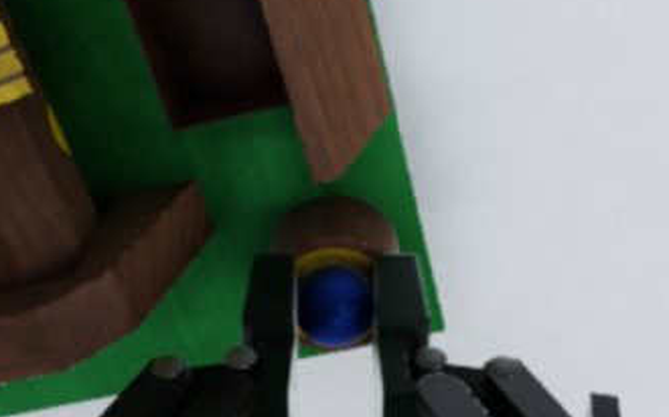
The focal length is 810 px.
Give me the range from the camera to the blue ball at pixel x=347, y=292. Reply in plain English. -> The camera sees the blue ball at pixel x=347, y=292 at a depth of 13.2 cm.
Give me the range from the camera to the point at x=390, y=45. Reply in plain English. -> The camera sees the point at x=390, y=45 at a depth of 14.9 cm.
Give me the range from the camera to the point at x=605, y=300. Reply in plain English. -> The camera sees the point at x=605, y=300 at a depth of 17.7 cm.
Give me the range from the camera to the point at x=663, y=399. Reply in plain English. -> The camera sees the point at x=663, y=399 at a depth of 19.2 cm.
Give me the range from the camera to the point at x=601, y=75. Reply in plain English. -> The camera sees the point at x=601, y=75 at a depth of 15.2 cm.
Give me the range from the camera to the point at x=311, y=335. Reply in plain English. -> The camera sees the point at x=311, y=335 at a depth of 13.4 cm.
